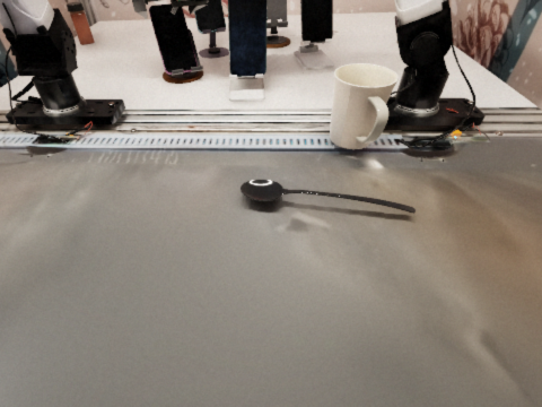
Operator: Give me the depth of the white mug seen at (x=357, y=114). Answer in a sentence.
Robot: The distance between the lens and the white mug seen at (x=357, y=114) is 43.6 centimeters.
Operator: Give me the depth of the black spoon seen at (x=263, y=187). Answer in a sentence.
Robot: The distance between the lens and the black spoon seen at (x=263, y=187) is 40.6 centimeters.
Operator: Give me the depth of the white phone stand seen at (x=311, y=58). Answer in a sentence.
Robot: The distance between the lens and the white phone stand seen at (x=311, y=58) is 76.6 centimeters.
Operator: Give me the depth of pixel (x=376, y=31). Tell me briefly.
Robot: The distance between the lens and pixel (x=376, y=31) is 95.4 centimeters.
Operator: Give me the depth of pixel (x=505, y=72). Tell me briefly.
Robot: The distance between the lens and pixel (x=505, y=72) is 79.7 centimeters.
Operator: Give me the depth of pixel (x=195, y=85). Tell me briefly.
Robot: The distance between the lens and pixel (x=195, y=85) is 66.7 centimeters.
Operator: is pixel (x=361, y=114) behind pixel (x=234, y=11) depth-wise
(yes/no)
Robot: no
Operator: Which of pixel (x=339, y=114) or pixel (x=146, y=120) is the shorter distance from the camera? Answer in a sentence.
Robot: When pixel (x=339, y=114) and pixel (x=146, y=120) are compared by distance to the camera, the closer is pixel (x=339, y=114).
